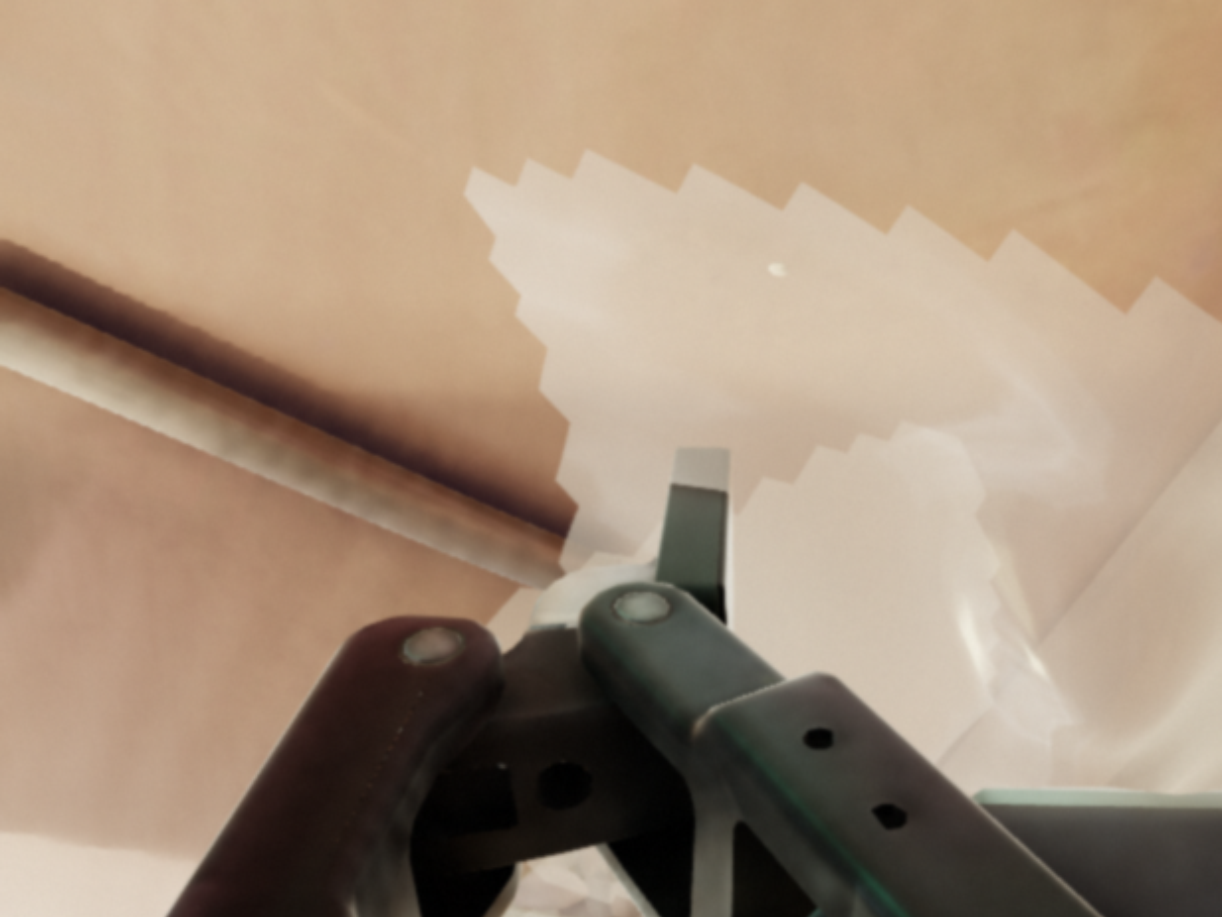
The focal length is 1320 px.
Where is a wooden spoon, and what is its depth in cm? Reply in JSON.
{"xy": [119, 367], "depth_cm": 22.5}
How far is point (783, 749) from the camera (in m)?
0.092
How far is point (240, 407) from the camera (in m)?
0.235
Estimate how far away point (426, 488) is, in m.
0.252
